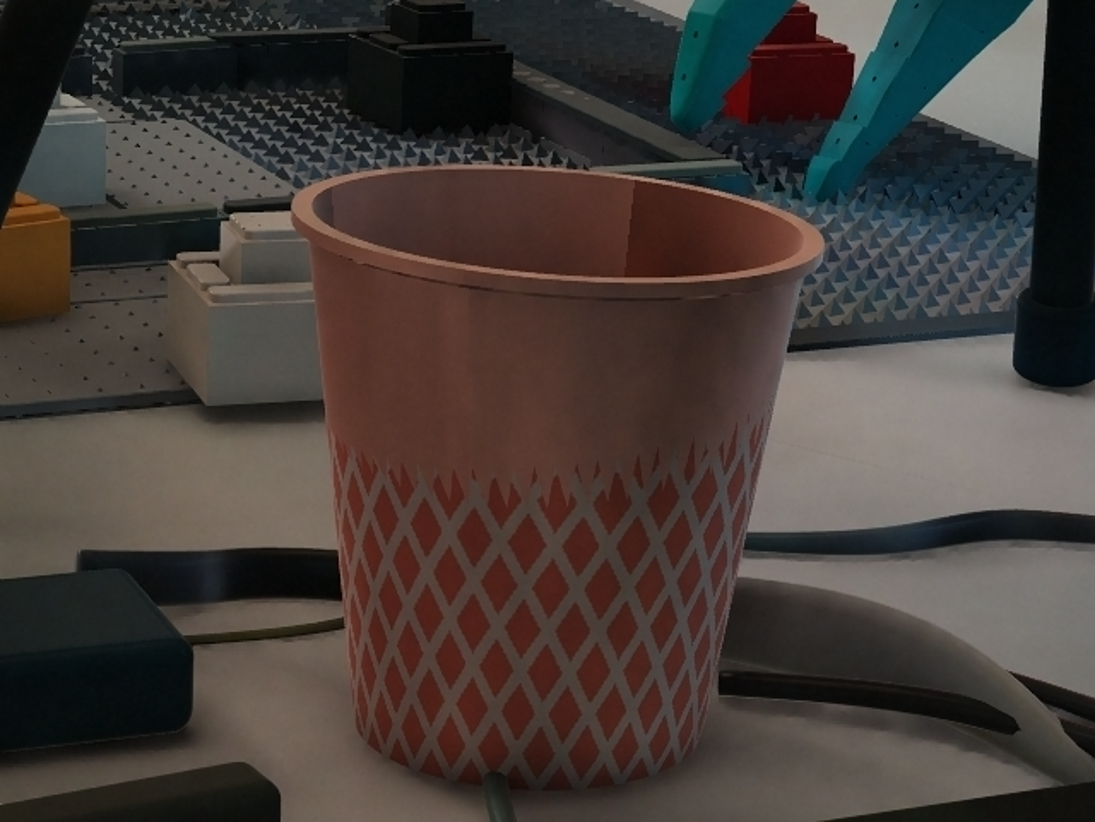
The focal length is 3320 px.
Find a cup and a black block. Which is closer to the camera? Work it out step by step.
Cup: at (462, 326), depth ≈ 43.5 cm
Black block: at (413, 65), depth ≈ 84.4 cm
Comparison: 43.5 < 84.4
Answer: cup
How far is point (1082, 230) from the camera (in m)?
0.658
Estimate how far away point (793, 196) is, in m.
0.812
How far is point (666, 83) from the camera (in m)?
0.926
